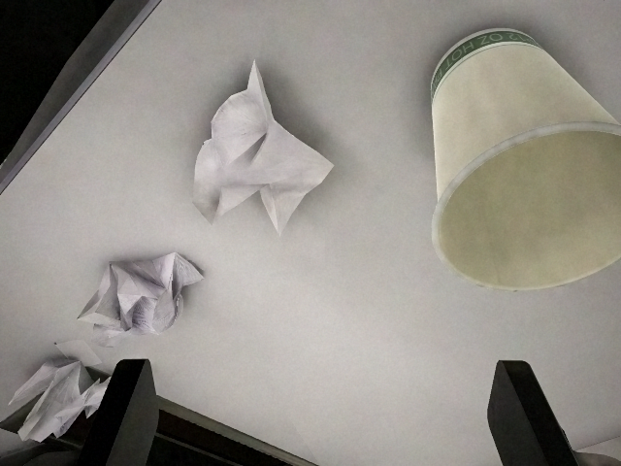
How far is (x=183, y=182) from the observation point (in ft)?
1.122

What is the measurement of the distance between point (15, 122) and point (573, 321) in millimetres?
1293

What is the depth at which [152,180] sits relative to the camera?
341mm

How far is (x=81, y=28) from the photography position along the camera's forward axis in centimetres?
115.4

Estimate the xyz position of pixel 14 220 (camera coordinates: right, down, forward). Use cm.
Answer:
(-19.2, -0.8, 36.5)

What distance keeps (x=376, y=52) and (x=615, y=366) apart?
1.227 ft

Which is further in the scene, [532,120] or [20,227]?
[20,227]

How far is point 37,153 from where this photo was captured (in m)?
0.327

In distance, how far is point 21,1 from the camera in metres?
1.115

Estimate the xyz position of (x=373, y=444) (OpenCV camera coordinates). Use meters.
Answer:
(0.066, 0.224, 0.597)

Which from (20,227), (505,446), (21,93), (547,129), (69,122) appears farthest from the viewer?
(21,93)

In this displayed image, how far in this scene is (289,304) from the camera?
42.7cm

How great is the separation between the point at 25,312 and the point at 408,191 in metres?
0.305

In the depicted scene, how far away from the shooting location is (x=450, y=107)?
0.247 meters

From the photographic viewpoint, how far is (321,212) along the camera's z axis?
36.0cm

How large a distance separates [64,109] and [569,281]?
11.32 inches

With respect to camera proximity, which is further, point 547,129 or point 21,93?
point 21,93
